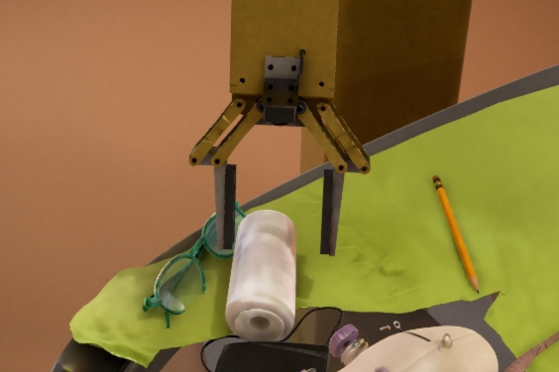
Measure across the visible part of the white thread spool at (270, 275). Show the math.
Physical size ~ 5.3 cm
Edges: (230, 274), (295, 276)
Apparent size = sqrt((295 - 230)**2 + (276 - 274)**2) = 65 px
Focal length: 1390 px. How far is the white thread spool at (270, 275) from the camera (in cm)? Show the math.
Distance = focal length * physical size / apparent size = 1390 * 5.3 / 65 = 113.3 cm
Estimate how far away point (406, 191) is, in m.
1.263
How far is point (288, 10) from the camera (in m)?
1.064
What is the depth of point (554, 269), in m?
1.198
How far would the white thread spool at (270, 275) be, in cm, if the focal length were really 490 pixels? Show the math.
Distance = focal length * physical size / apparent size = 490 * 5.3 / 65 = 40.0 cm
